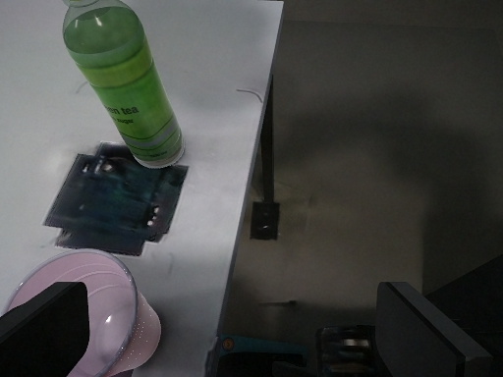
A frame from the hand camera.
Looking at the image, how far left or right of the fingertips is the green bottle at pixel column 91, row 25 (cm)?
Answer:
Left by 11.6cm.
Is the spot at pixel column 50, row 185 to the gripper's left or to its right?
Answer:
Left.
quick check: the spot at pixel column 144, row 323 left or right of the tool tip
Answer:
Left.
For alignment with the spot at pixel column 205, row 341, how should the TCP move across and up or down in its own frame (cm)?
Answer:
Left by 3.7cm and down by 13.1cm.
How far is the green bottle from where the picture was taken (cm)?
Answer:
25.1cm.
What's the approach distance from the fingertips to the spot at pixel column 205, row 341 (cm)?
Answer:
19.0cm.
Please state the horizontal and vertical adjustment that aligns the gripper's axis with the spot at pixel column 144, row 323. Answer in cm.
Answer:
Left by 7.5cm and down by 8.4cm.
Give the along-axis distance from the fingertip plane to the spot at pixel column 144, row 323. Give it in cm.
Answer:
13.7cm.
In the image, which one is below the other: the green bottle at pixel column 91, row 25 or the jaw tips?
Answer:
The jaw tips.
